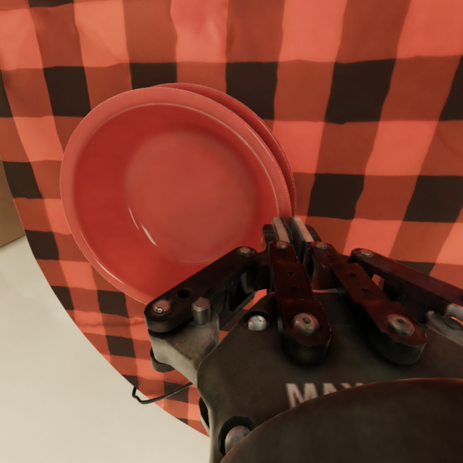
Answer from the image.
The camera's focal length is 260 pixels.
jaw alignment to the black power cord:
left 5 inches; down 12 inches
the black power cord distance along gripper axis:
3 inches
